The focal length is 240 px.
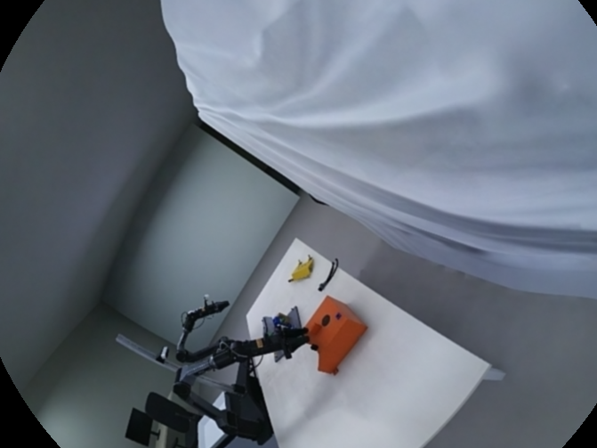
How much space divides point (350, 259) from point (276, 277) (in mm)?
978

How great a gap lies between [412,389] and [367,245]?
1.815 meters

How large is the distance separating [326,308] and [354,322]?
0.129 meters

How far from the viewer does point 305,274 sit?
1.218 metres

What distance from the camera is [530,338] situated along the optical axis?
1.985 feet

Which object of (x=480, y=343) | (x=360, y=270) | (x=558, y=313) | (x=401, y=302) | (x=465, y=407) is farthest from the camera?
(x=360, y=270)

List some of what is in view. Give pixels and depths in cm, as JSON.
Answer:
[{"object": "hood", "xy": [329, 338], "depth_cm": 65.6}]

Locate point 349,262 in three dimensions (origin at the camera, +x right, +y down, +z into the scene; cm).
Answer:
(50.1, 38.2, 228.4)

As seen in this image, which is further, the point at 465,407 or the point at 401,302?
the point at 401,302

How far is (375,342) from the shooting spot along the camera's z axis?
61.2 centimetres

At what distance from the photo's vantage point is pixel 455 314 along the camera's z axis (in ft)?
3.486

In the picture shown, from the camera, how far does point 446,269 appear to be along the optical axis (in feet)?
4.216

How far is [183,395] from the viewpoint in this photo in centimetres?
58.3

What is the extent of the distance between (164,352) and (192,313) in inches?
12.78

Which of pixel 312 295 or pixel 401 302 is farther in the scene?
pixel 401 302

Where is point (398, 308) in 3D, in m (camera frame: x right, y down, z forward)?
(0.288, 0.251, 0.618)

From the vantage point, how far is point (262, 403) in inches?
36.56

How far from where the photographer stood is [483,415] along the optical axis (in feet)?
1.898
